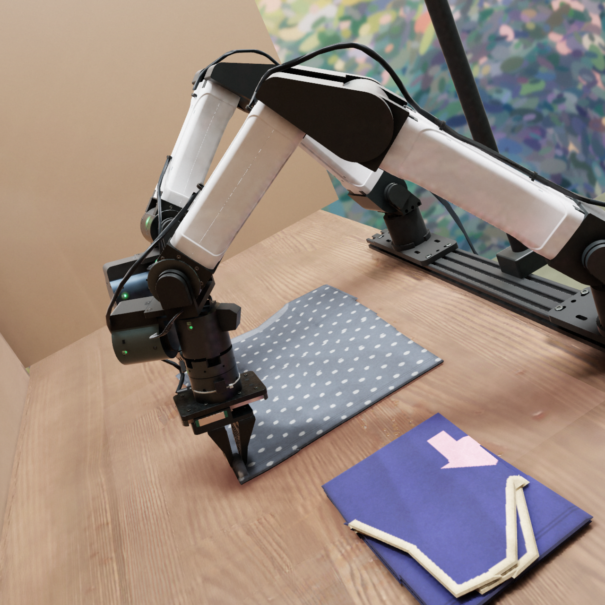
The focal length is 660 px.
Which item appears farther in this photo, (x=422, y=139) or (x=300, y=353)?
(x=300, y=353)

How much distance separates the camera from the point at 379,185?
1.067 m

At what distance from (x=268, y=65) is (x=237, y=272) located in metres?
0.633

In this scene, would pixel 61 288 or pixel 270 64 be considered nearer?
pixel 270 64

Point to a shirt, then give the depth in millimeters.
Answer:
(402, 495), 631 millimeters

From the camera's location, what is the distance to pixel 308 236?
1.520 m

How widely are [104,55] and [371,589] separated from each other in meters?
1.250

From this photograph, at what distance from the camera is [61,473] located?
3.286 feet

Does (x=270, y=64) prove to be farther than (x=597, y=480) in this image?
Yes

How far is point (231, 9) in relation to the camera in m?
1.482

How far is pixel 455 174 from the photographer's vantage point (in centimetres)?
62.1

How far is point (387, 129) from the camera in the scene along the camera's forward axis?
0.589 meters

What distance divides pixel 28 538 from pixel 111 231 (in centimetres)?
80.0

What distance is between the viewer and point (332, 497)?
0.670 m

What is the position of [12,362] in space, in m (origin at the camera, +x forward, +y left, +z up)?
(1.403, 0.616, -0.127)

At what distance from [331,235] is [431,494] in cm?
90.5

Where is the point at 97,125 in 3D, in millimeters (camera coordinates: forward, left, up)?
(1451, 451, 390)

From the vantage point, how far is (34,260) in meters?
1.481
